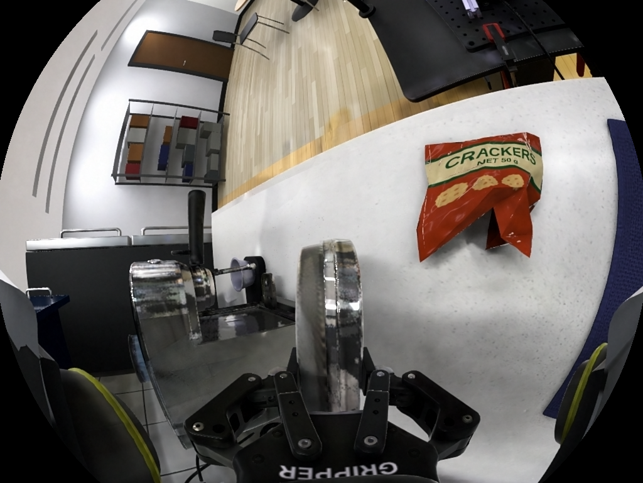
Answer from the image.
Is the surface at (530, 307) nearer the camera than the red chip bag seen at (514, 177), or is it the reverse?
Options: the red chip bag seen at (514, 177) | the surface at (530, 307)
the red chip bag seen at (514, 177)
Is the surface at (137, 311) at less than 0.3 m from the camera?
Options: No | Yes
Yes
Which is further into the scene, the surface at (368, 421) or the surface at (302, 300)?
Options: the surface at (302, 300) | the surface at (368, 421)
the surface at (302, 300)
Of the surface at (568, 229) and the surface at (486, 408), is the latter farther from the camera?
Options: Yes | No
Yes
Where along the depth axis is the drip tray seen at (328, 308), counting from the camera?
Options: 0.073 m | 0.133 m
0.133 m
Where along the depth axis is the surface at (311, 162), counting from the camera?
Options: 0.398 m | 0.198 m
0.398 m
